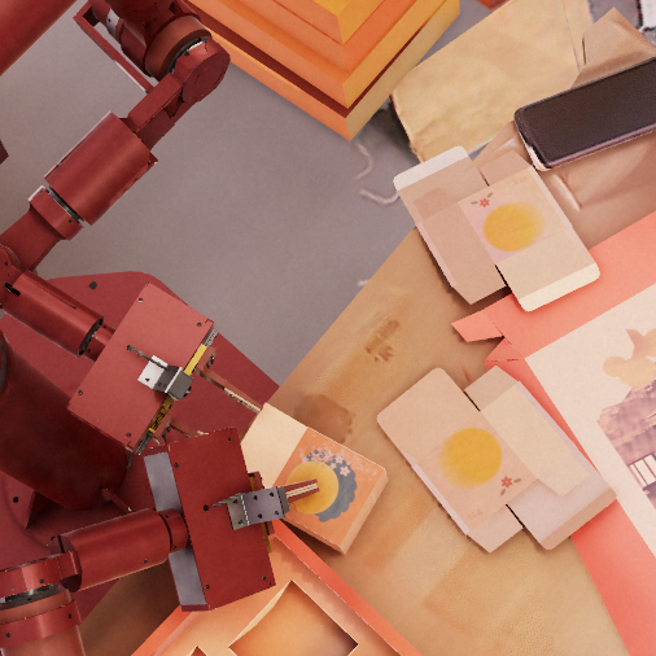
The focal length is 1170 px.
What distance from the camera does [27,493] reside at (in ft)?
5.54

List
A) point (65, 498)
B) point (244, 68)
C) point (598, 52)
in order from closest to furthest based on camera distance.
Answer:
point (598, 52) → point (65, 498) → point (244, 68)

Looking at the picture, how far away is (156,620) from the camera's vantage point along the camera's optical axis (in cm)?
109.8

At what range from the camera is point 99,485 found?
160.3 cm

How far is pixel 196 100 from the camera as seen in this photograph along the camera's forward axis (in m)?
1.16

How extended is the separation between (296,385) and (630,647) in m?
0.39

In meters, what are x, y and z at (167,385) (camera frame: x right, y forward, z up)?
(-0.144, 1.040, -0.052)

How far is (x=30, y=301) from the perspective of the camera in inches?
42.33

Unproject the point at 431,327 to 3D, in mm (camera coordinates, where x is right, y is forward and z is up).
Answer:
(101, 1163, 0)

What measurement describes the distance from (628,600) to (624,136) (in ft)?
1.50

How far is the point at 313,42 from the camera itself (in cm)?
195.0

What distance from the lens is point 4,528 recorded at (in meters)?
1.68

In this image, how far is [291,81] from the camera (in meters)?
2.05

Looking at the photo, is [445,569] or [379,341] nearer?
[445,569]

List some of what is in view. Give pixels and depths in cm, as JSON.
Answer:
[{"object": "small flattened box", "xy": [466, 460], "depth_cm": 110.2}, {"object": "black phone", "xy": [630, 99], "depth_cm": 120.6}, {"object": "small beige box", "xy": [479, 222], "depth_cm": 118.1}]

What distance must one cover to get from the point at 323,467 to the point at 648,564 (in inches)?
11.85

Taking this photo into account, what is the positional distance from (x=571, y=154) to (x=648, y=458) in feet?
1.05

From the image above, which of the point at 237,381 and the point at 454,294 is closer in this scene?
the point at 454,294
